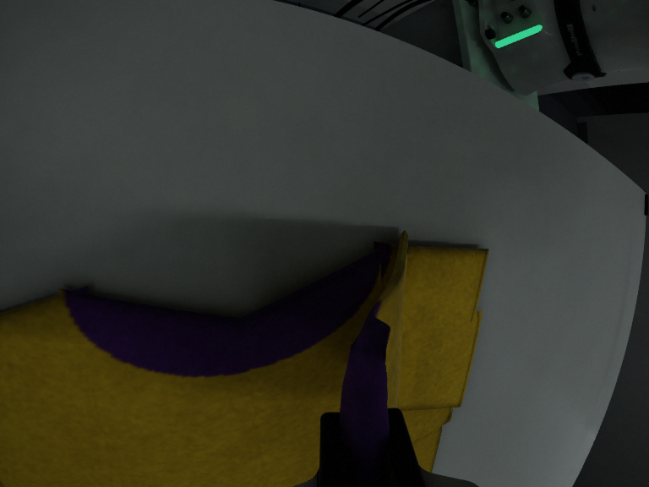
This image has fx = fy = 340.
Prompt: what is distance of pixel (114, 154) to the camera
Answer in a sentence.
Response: The depth of pixel (114, 154) is 0.106 meters.

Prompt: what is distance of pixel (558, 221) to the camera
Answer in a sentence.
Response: The depth of pixel (558, 221) is 0.284 meters.

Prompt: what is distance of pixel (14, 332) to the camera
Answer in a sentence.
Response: The depth of pixel (14, 332) is 0.086 meters.

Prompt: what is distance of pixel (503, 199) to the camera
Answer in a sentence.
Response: The depth of pixel (503, 199) is 0.224 meters.

